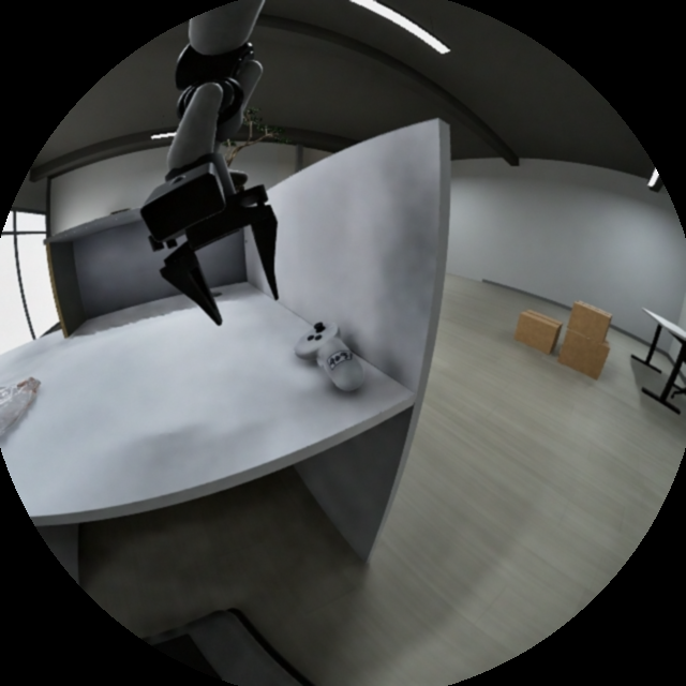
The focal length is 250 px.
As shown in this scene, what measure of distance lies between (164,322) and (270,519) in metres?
0.765

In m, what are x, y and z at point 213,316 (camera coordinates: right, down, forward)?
(-0.117, -0.024, 0.202)

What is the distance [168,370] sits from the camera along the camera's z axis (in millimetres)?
293

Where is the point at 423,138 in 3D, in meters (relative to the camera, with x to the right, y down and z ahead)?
(0.075, -0.189, 0.165)

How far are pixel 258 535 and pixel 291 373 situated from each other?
0.781 metres

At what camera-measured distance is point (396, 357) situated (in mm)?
280

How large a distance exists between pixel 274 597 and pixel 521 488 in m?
1.068

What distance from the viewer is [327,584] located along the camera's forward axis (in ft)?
1.680

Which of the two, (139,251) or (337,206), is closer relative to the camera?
(337,206)

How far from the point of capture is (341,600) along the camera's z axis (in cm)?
45.9

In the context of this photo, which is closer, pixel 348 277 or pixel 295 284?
pixel 348 277

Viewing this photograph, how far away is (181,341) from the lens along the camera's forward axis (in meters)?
0.381

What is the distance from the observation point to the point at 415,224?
20.9 centimetres

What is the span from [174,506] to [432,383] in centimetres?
161.5

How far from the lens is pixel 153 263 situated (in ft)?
2.068

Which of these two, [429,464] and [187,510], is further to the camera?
[429,464]

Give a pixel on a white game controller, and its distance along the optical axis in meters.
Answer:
(348, 372), 0.250 meters

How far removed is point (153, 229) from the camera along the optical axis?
8.6 cm
